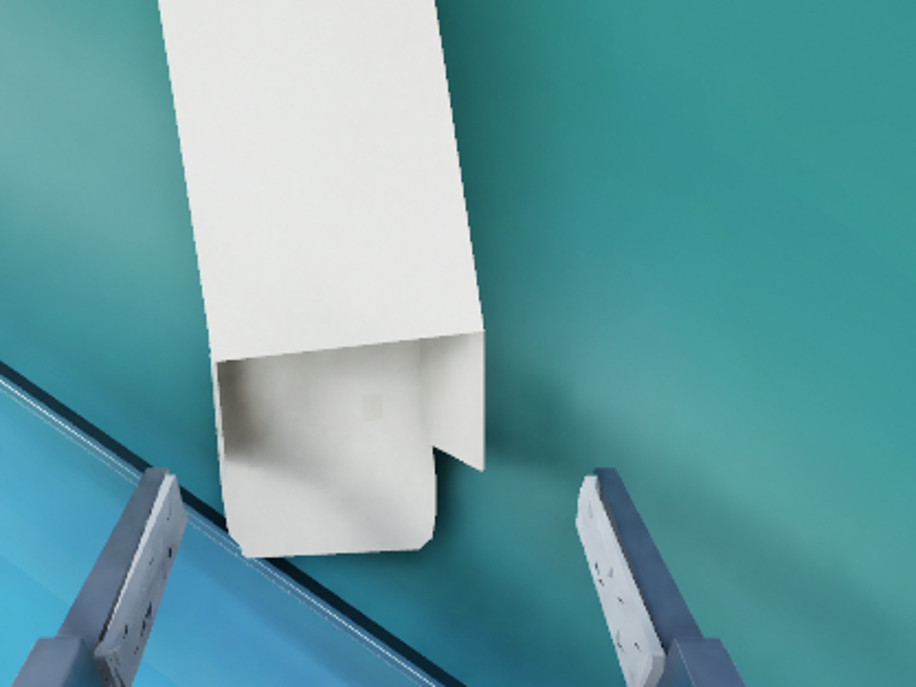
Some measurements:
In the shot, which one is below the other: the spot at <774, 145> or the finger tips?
the finger tips
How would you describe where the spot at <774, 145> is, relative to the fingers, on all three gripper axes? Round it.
4 inches to the right, then 2 inches up, then 3 inches forward
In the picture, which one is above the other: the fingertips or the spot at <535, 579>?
the fingertips
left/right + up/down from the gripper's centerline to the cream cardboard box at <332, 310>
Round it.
0 inches to the left, then 1 inch up
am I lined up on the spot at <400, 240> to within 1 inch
no
